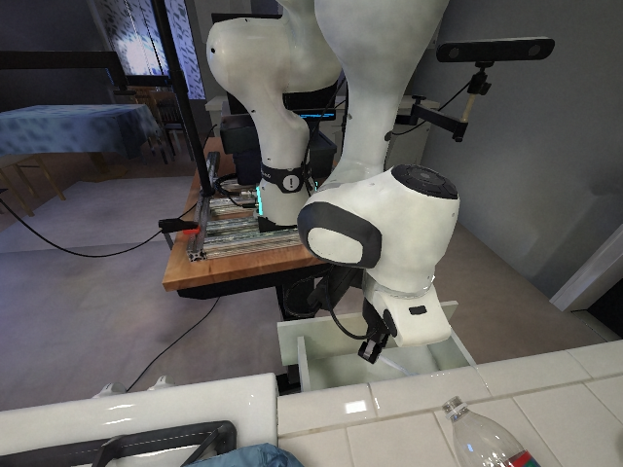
The camera is separated from the stove grate at column 219, row 442 by 26.7 centimeters.
The camera is separated from pixel column 170, row 287 by 52.6 centimeters.
The camera is separated from pixel column 230, row 241 by 56.7 centimeters.
The camera is separated from pixel column 348, row 360 by 52.1 centimeters.
The camera is separated from pixel column 232, row 321 by 142.0 centimeters.
The camera is separated from pixel column 194, row 413 by 29.6 centimeters.
